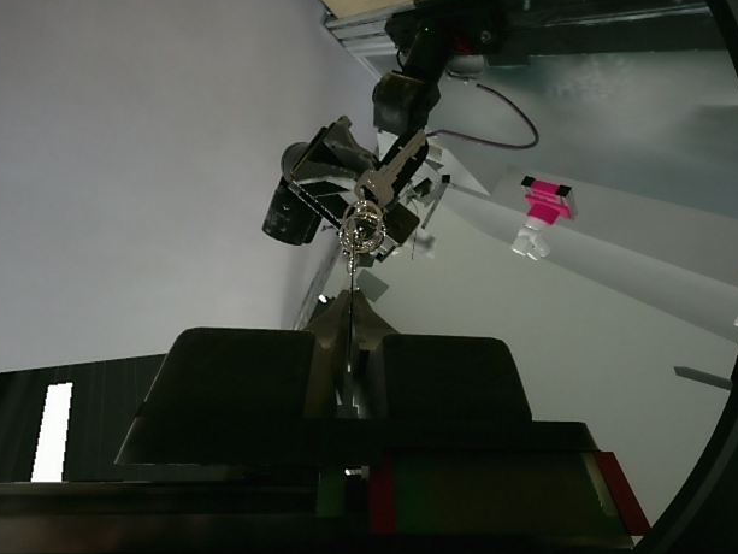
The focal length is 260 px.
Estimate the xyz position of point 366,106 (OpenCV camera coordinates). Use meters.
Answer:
(-0.008, -0.461, 0.702)

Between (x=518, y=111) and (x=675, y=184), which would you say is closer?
(x=518, y=111)

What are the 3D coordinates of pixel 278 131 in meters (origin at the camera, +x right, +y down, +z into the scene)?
(-0.213, -0.339, 0.602)

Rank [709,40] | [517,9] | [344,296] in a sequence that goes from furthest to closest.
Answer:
[517,9], [709,40], [344,296]

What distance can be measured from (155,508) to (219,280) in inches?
30.48

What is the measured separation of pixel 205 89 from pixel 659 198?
3.127ft

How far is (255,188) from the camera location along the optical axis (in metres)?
0.64

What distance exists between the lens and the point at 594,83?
36.2 centimetres

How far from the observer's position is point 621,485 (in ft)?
0.10

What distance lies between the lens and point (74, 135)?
1.374ft

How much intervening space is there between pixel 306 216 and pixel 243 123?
15.46 inches

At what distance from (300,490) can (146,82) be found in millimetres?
657

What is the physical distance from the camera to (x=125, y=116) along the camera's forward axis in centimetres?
44.3

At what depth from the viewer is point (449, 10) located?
13.79 inches

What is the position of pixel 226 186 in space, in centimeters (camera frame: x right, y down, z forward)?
(-33.1, -21.0, 59.4)

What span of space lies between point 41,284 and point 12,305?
0.188ft

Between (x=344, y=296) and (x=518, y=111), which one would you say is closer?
(x=344, y=296)

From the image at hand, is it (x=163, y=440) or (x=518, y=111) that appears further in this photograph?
(x=518, y=111)

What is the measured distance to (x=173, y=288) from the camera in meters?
0.64

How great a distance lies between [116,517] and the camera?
0.097 feet

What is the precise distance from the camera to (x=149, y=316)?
637 millimetres

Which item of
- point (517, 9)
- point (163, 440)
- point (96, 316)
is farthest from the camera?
point (96, 316)

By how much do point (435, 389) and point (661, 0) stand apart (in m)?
0.43
